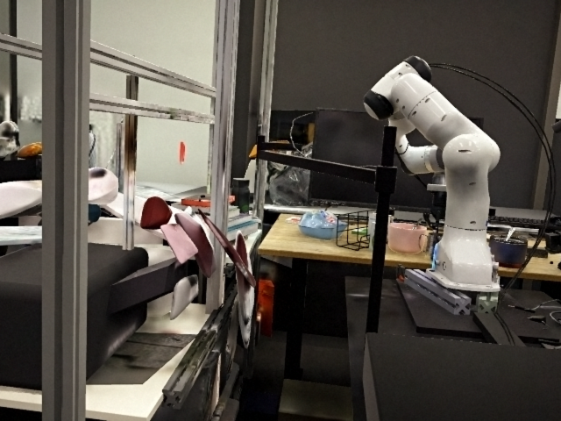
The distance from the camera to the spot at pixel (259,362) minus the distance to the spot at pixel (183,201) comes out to 0.70 m.
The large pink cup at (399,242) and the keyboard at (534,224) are 0.79 m apart.
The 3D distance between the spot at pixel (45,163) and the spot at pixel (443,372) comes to 0.62 m.
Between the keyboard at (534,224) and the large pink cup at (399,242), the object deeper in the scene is the keyboard.
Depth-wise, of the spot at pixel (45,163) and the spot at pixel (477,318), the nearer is the spot at pixel (45,163).
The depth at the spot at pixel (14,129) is 1.99 m.
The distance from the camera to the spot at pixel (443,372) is 0.81 m.
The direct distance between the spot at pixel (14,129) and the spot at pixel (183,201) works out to 0.68 m.
